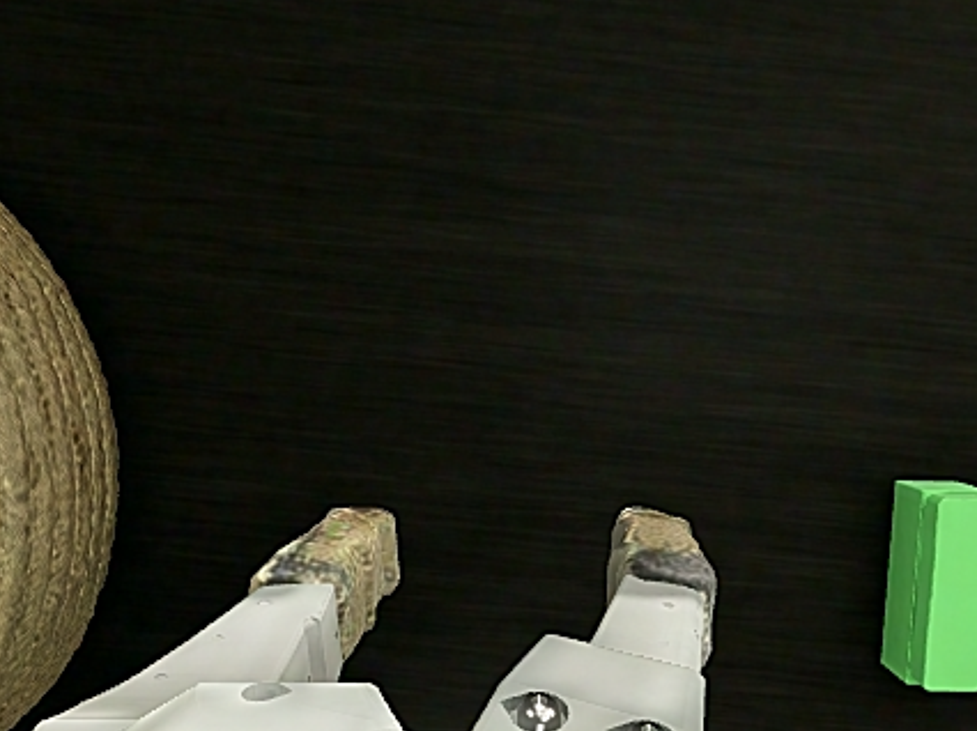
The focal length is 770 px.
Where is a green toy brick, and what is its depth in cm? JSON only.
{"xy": [918, 621], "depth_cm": 21.5}
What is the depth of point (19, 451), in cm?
17.5
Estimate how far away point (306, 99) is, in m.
0.212
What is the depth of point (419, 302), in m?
0.219
